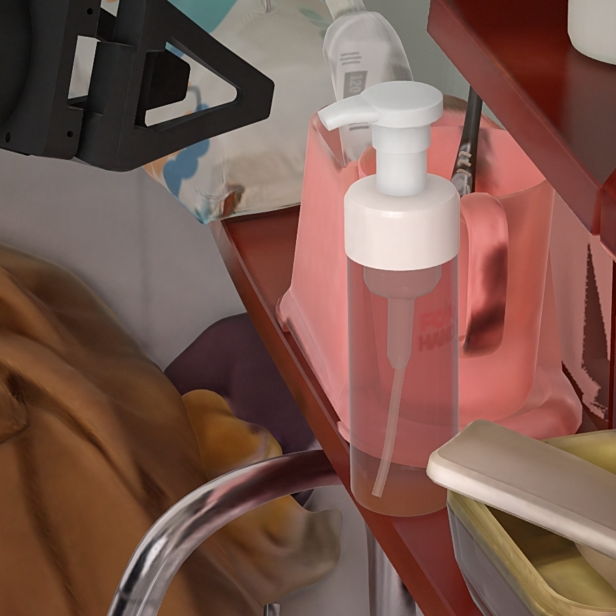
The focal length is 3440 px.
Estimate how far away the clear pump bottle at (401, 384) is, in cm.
135.7
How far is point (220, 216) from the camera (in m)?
1.645
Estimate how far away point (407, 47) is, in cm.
169.9
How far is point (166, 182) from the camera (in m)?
1.667
